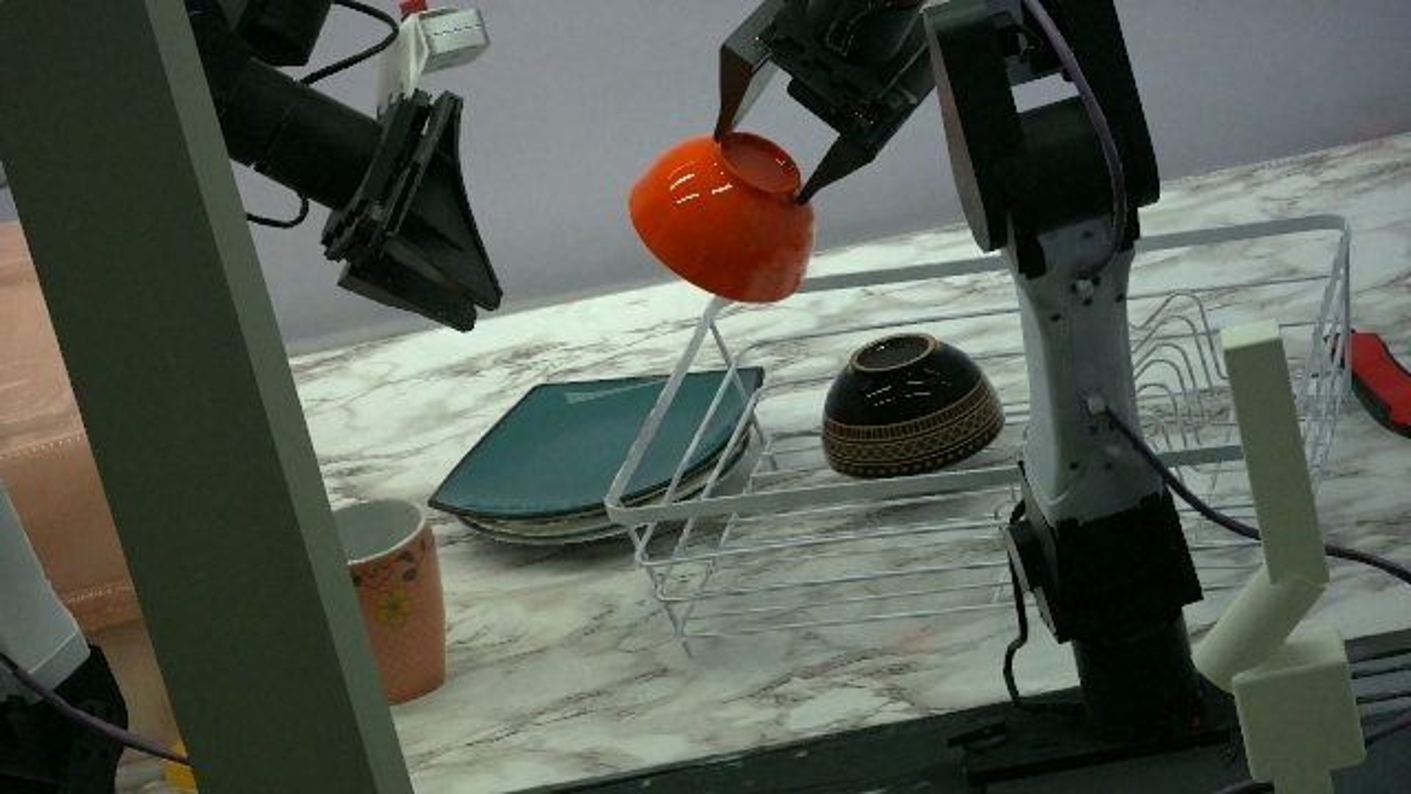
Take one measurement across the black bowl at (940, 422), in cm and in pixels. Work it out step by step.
Physical span: about 10.7 cm
Edges: (822, 413), (998, 395)
Apparent span = sqrt((998 - 822)^2 + (413 - 395)^2) = 177 px
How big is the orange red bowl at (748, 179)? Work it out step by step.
Physical span: about 10.9 cm
Edges: (666, 150), (800, 284)
Apparent span = sqrt((800 - 666)^2 + (284 - 150)^2) = 190 px
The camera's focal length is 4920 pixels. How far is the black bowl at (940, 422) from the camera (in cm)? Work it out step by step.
Distance from the camera = focal length * physical span / apparent span = 4920 * 10.7 / 177 = 297.4 cm
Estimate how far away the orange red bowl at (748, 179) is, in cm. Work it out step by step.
Distance from the camera = focal length * physical span / apparent span = 4920 * 10.9 / 190 = 282.3 cm
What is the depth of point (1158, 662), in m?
2.61
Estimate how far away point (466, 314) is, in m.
2.83
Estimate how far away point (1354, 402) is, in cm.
297.6
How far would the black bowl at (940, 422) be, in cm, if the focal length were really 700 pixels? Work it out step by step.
Distance from the camera = focal length * physical span / apparent span = 700 * 10.7 / 177 = 42.3 cm
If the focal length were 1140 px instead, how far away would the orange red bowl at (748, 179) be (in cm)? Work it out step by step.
Distance from the camera = focal length * physical span / apparent span = 1140 * 10.9 / 190 = 65.4 cm
